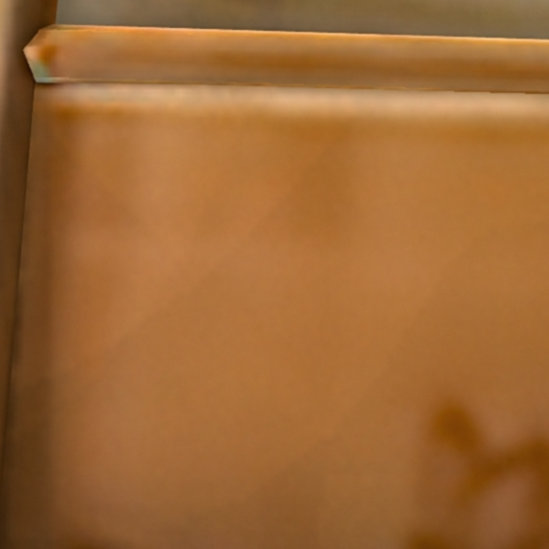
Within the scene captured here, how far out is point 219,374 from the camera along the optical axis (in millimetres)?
61

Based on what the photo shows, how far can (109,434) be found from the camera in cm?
6.1

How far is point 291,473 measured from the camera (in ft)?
0.200

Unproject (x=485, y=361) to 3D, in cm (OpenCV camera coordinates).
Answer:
(1.4, 0.6, 6.2)

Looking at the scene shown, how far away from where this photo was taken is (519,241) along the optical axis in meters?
0.063

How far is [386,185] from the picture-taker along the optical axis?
0.207 ft

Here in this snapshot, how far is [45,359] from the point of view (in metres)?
0.061

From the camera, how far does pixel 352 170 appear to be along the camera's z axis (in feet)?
0.207

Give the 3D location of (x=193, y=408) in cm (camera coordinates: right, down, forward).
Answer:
(-0.5, 0.9, 6.1)

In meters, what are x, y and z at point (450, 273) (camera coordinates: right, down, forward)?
(0.012, 0.000, 0.063)

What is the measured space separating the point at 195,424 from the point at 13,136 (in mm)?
23

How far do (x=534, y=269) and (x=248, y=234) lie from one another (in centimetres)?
2.0

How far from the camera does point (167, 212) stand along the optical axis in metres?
0.062

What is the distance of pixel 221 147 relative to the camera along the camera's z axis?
63 mm
